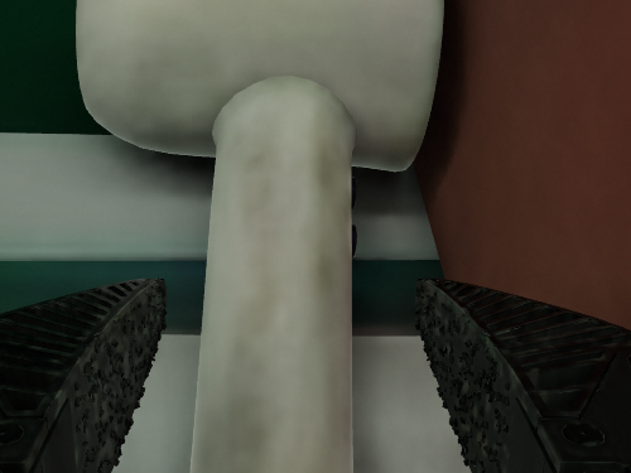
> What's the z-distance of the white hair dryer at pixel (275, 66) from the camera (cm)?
23.3 cm
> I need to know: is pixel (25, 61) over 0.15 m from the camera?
Yes
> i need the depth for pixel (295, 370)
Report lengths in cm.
19.4 cm
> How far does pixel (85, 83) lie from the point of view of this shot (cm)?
24.3 cm
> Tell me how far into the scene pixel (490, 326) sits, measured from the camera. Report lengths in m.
0.143 m
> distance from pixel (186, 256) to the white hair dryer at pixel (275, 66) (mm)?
68 mm
